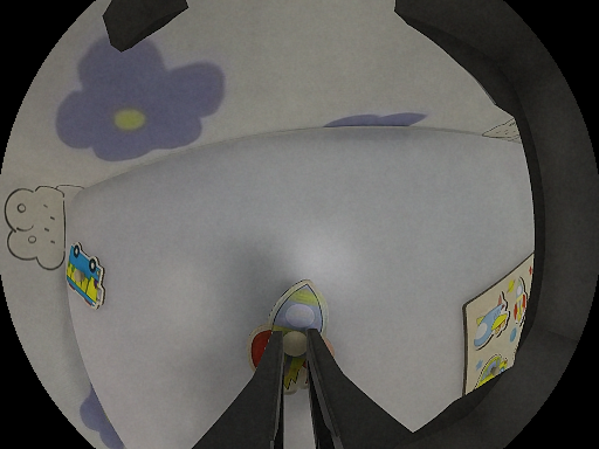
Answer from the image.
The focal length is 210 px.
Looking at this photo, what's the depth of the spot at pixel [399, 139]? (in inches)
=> 7.1 inches or so.
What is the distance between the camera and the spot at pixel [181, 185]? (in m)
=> Roughly 0.158 meters from the viewpoint.
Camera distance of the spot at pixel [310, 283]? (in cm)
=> The camera is 10.1 centimeters from the spot at pixel [310, 283].
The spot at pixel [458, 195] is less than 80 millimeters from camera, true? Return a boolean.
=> false
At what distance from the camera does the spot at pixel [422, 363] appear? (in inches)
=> It's 5.4 inches away.
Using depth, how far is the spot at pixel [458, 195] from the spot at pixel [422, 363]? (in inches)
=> Approximately 6.6 inches.
